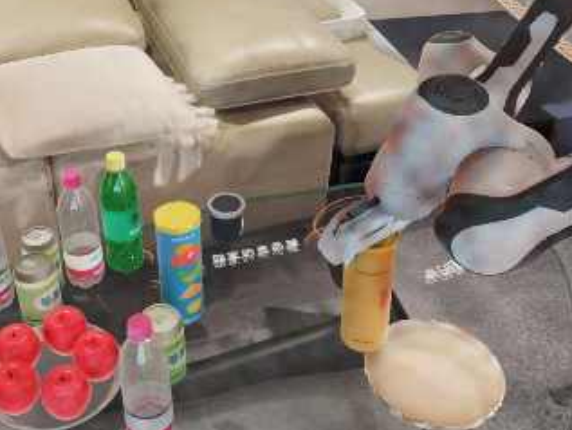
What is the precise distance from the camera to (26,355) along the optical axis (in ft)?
3.424

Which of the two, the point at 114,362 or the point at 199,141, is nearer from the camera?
the point at 114,362

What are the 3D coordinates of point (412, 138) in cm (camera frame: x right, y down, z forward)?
(13.4, -8.3, 80.0)

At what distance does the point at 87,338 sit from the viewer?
3.460 feet

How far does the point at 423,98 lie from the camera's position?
782 millimetres

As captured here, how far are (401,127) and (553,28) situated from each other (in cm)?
40.2

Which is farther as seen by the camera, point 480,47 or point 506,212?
point 480,47

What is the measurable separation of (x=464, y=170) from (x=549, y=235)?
11.4cm

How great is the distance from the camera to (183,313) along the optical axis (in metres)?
1.163

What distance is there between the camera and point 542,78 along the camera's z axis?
2480mm

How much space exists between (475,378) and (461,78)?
20.20 inches

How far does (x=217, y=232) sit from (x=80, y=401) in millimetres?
445

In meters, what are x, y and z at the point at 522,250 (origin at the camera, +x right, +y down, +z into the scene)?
(0.226, 0.033, 0.744)

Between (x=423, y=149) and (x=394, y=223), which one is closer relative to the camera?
(x=423, y=149)

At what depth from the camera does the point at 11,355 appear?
1035 millimetres

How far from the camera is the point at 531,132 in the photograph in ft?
2.672

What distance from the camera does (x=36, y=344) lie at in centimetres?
106.1

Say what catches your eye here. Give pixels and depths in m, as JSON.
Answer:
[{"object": "water bottle", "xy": [152, 392], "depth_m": 0.914}, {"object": "yellow chips can", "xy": [359, 291], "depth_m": 1.023}, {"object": "beige plate", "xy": [446, 376], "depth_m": 1.126}, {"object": "green soda bottle", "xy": [127, 226], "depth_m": 1.205}, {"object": "green can", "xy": [31, 268], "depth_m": 1.108}, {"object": "blue canister", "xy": [188, 273], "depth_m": 1.118}]
